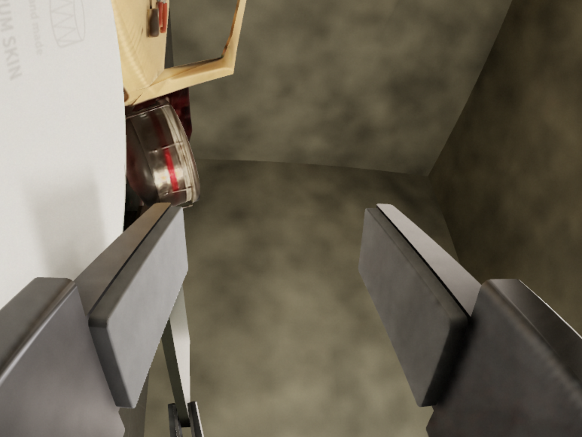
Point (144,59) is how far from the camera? about 77.0 centimetres
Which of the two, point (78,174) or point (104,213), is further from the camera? point (104,213)
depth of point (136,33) about 67.9 centimetres
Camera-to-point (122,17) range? about 59.0 centimetres
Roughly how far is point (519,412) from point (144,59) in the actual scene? about 92.6 centimetres
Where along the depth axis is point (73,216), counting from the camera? about 31.1 centimetres
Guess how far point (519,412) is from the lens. about 2.9 centimetres
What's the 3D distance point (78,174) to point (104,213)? about 7.9 centimetres
